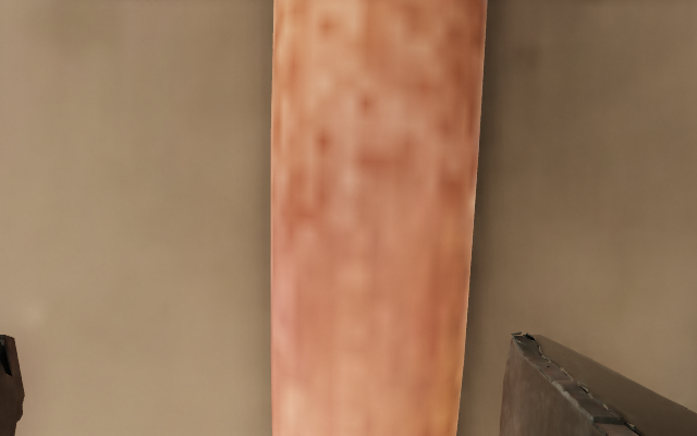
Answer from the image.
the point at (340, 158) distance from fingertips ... 2.8 cm.
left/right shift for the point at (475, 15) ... Right by 2.6 cm.
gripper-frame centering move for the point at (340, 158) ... Right by 1.0 cm, up by 2.5 cm.
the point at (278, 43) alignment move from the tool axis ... Right by 0.2 cm, up by 3.5 cm.
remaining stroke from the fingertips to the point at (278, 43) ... 2.2 cm.
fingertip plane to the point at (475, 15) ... 2.1 cm.
